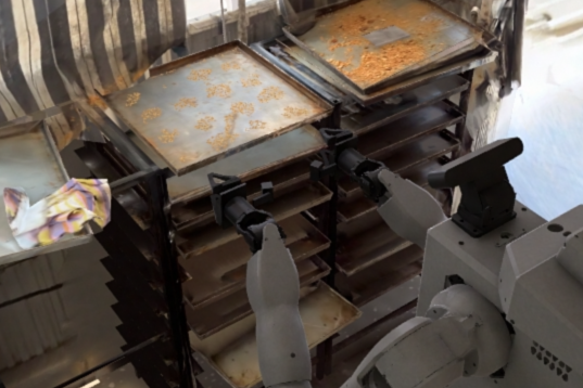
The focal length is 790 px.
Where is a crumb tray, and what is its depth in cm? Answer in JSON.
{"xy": [380, 65], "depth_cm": 216.6}
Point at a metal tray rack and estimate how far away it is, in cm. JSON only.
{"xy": [170, 366], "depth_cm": 234.1}
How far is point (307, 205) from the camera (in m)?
2.13
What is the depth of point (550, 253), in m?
1.14
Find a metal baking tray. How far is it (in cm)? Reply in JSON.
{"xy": [190, 124], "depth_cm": 197.6}
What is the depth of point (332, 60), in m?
2.20
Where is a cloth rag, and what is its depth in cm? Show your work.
Position in the image: (80, 194)
Opposite edges: (7, 219), (110, 204)
Span in pixels = √((110 - 7)² + (219 - 204)²) = 104 px
Actual span ≈ 22.2 cm
Distance from the camera = focal length × actual span / span in pixels = 790 × 22.2 / 104 = 168.6 cm
